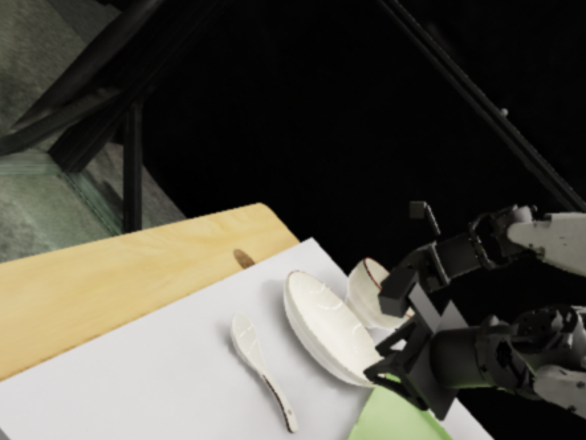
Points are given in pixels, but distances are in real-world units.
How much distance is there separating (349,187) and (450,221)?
30.2cm

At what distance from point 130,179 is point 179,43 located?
401mm

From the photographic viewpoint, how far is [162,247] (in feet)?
2.728

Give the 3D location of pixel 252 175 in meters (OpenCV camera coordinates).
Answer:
(-0.115, -0.127, 2.118)

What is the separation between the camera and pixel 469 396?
2.075 m

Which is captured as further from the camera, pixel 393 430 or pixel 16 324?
pixel 393 430

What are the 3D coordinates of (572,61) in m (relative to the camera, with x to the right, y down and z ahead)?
(0.735, -0.417, 1.904)

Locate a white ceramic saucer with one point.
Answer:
(332, 347)

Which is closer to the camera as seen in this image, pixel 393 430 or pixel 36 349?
pixel 36 349

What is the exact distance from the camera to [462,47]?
1978mm

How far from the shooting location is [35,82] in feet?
7.928

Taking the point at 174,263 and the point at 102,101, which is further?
the point at 102,101

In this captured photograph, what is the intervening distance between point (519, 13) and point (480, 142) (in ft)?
1.153

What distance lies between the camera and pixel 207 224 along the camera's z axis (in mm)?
977

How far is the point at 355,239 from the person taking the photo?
2077mm

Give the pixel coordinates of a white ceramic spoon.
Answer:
[241,321]

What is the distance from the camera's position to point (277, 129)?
2.113 metres

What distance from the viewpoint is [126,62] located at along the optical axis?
78.18 inches

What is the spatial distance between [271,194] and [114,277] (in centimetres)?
141.2
